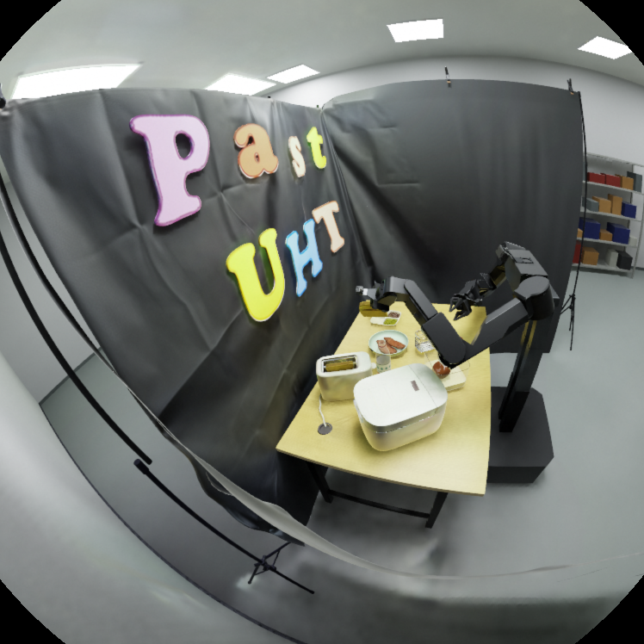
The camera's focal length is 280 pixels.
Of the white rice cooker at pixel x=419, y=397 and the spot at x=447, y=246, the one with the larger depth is the spot at x=447, y=246.
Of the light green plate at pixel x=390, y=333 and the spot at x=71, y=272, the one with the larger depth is the light green plate at pixel x=390, y=333.
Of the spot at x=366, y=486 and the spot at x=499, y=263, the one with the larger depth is the spot at x=366, y=486.
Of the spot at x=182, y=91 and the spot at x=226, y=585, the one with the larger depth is the spot at x=226, y=585.
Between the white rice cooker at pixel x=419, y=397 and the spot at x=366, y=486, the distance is 96.6 cm.
